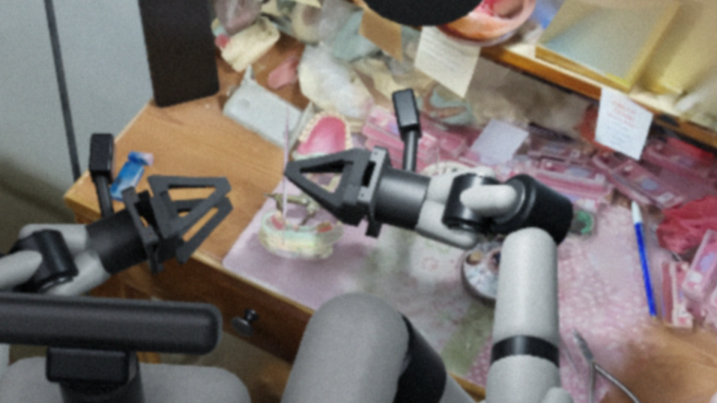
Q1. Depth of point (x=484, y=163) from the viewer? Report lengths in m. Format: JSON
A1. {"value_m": 2.37}

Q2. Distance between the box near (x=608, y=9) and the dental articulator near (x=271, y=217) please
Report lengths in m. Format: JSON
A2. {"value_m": 0.42}

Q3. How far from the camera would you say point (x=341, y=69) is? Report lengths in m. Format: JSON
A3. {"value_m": 2.43}

